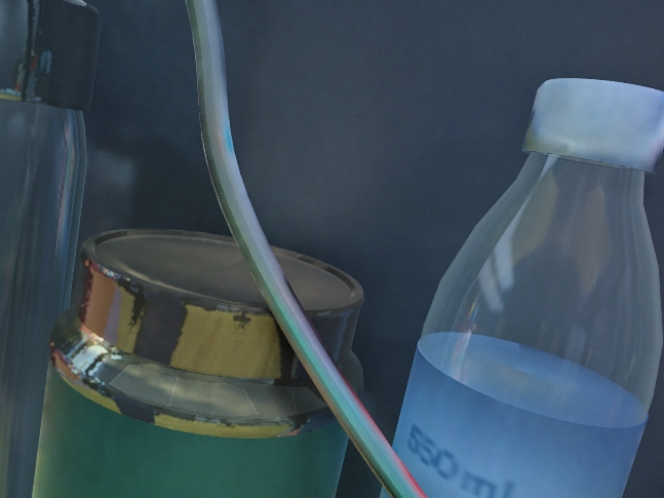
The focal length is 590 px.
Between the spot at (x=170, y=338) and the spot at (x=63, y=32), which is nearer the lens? The spot at (x=170, y=338).
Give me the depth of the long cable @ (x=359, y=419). Approximately 14.3 cm.
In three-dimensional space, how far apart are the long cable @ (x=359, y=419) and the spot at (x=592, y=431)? Approximately 5.5 cm.
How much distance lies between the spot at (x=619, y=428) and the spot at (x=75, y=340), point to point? Approximately 14.0 cm.
